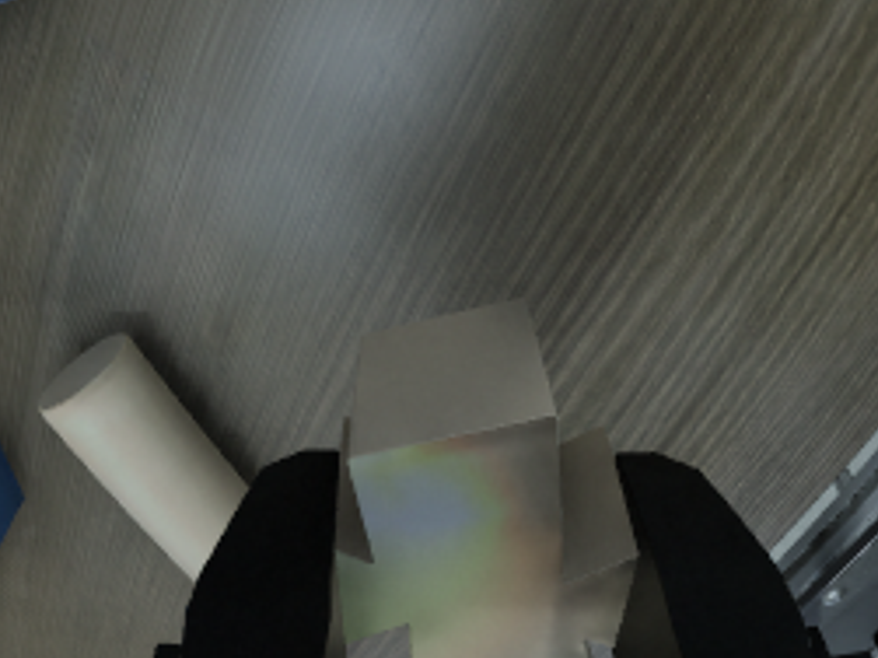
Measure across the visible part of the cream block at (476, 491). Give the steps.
Real size: about 4.1 cm
Endpoints: (339, 491), (622, 491)
Size in pixels = 622 - 339 = 283 px
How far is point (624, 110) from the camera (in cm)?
16.7
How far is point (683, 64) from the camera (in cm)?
16.1
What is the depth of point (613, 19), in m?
0.16
